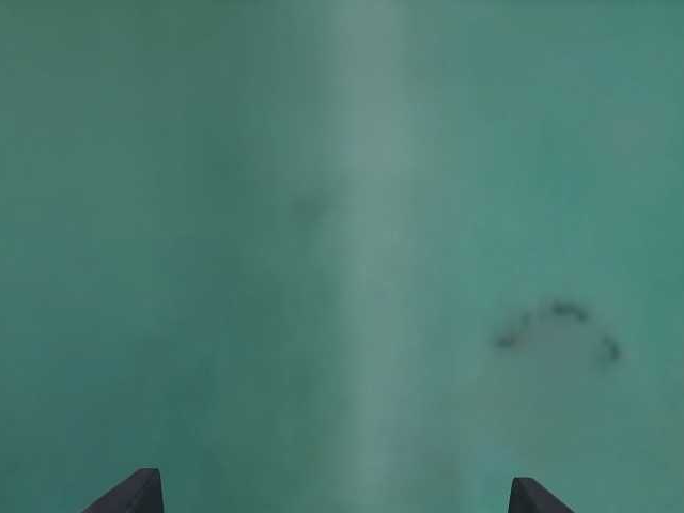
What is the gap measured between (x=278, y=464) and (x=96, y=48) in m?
0.16

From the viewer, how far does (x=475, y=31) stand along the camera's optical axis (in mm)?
263

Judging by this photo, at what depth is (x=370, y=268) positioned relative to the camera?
26.2 cm

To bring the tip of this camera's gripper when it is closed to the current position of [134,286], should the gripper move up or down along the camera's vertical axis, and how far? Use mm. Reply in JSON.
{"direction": "up", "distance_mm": 27}

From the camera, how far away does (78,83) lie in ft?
0.86

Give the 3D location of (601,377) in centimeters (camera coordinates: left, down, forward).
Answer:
(-9.1, 4.3, 26.2)

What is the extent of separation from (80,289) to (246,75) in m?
0.10

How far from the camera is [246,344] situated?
0.858ft

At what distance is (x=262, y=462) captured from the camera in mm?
261

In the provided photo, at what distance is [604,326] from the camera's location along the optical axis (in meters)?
0.26

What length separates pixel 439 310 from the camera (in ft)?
0.86

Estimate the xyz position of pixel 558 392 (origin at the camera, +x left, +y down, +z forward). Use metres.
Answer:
(-0.076, 0.048, 0.262)

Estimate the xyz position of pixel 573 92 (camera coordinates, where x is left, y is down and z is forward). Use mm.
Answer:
(-81, -58, 263)

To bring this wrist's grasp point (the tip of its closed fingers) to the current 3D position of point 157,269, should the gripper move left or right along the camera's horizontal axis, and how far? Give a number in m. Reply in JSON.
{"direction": "left", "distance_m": 0.063}

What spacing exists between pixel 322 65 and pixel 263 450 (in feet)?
0.45

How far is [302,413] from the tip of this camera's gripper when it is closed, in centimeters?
14.9

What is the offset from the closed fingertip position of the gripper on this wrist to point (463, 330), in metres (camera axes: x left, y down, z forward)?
(-0.044, -0.012, 0.148)

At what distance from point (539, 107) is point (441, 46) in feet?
0.13

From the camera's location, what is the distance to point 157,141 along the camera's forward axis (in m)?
0.26

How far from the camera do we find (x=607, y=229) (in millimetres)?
263

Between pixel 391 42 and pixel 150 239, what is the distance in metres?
0.11

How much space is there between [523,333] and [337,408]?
2.76 inches
